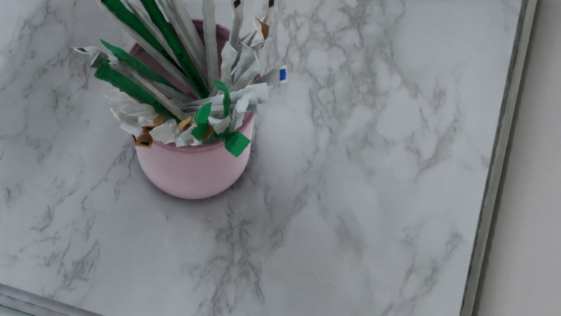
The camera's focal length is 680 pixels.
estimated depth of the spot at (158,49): 527 mm
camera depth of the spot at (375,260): 645 mm
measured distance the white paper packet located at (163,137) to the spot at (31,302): 277 mm
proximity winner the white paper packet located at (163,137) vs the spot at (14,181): the white paper packet located at (163,137)
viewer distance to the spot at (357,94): 694 mm
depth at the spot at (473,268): 672 mm
